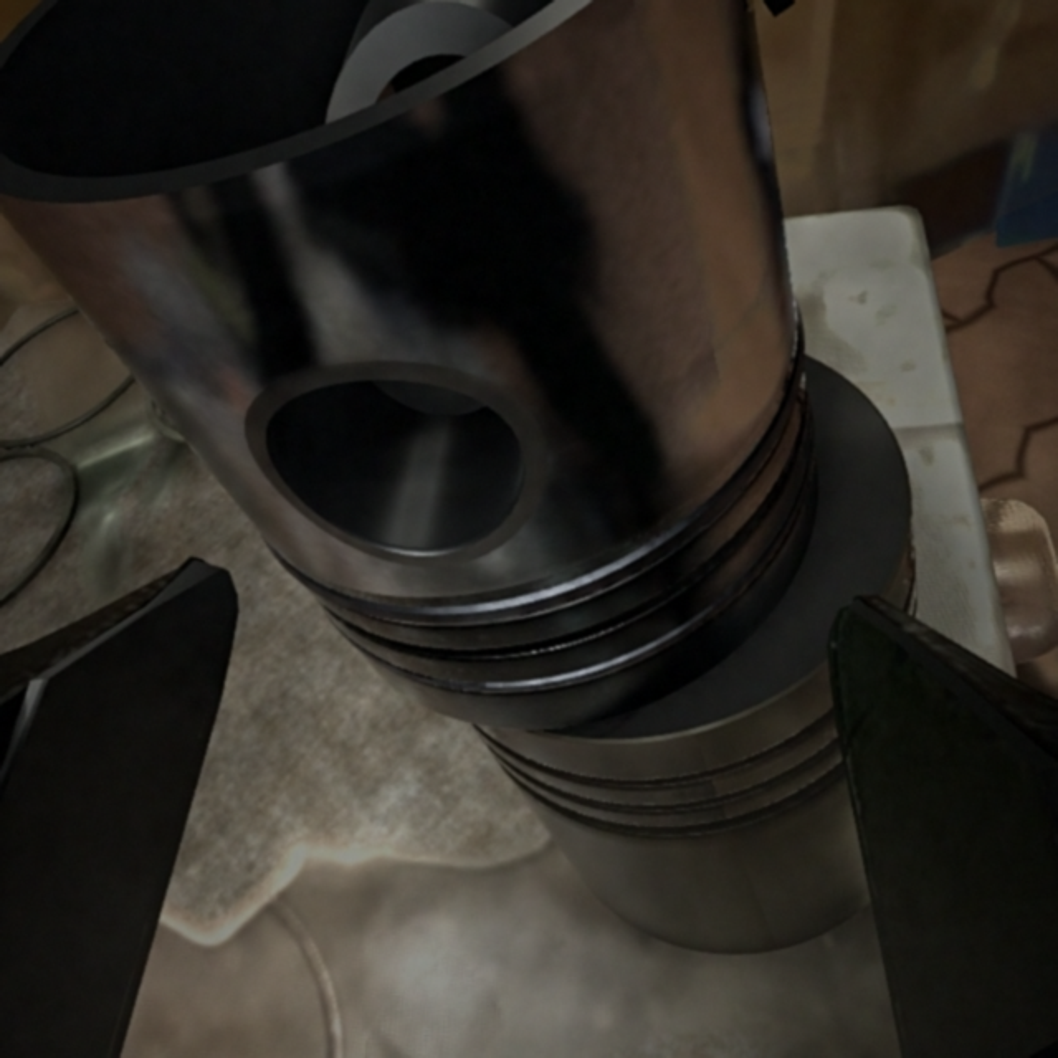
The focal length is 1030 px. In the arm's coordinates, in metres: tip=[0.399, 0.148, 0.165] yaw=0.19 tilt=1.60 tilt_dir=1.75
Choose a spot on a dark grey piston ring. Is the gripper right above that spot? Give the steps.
Dark grey piston ring: at (128, 381)
Where the gripper would land: (668, 840)
Error right in the image ~ -0.277 m
Error up in the image ~ 0.297 m
Image right, in the arm's axes = (cos(yaw), sin(yaw)) = (cos(0.19), sin(0.19)) = (0.982, 0.189)
Image up, in the arm's axes = (-sin(yaw), cos(yaw)) = (-0.189, 0.982)
Move = error right * image right + error up * image up = -0.277 * (0.982, 0.189) + 0.297 * (-0.189, 0.982) = (-0.328, 0.239) m
New position = tip + move = (0.399, 0.148) + (-0.328, 0.239) = (0.071, 0.387) m
Length of the move = sqrt((-0.328)**2 + 0.239**2) = 0.406 m
Lined up (within 0.02 m)? 0.406 >= 0.02, so no
